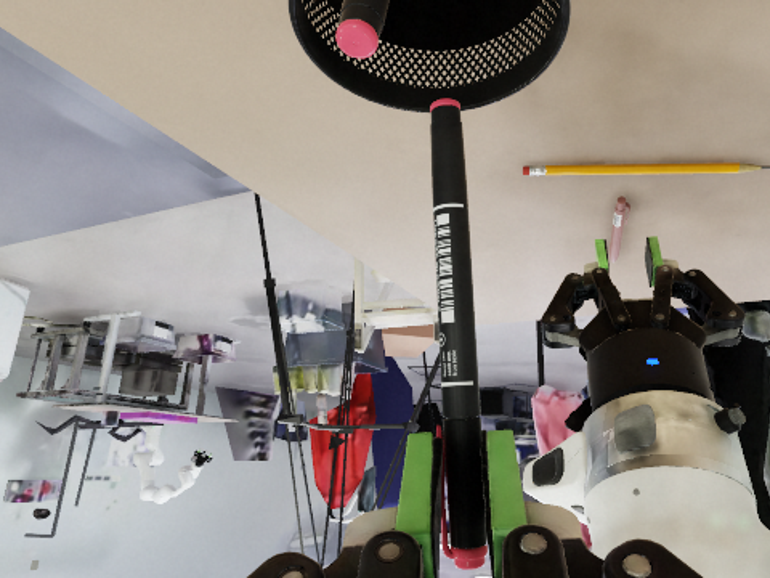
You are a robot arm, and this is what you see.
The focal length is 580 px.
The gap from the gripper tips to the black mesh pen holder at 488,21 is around 15.9 centimetres.
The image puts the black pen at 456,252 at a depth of 16.6 centimetres.
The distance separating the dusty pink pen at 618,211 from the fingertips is 37.5 centimetres.
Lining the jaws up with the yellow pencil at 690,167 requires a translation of 17.1 centimetres right and 3.5 centimetres up.
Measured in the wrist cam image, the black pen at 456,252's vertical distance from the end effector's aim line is 5.3 centimetres up.
